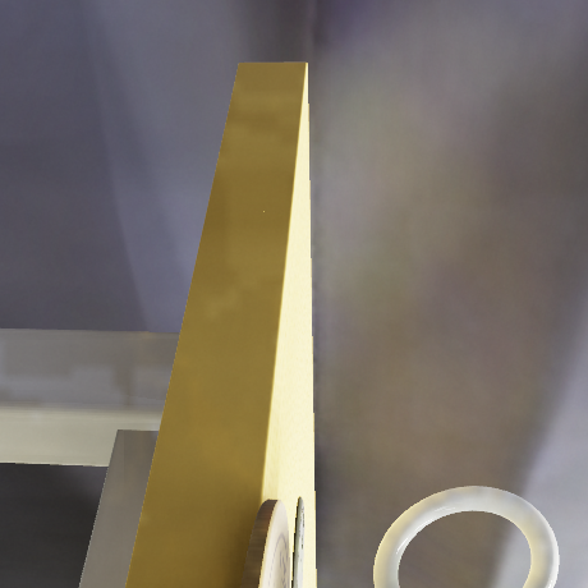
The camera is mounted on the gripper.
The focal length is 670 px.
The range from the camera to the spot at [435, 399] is 556 millimetres.
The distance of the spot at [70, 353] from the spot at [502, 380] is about 358 millimetres.
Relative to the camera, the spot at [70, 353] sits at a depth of 250 millimetres.
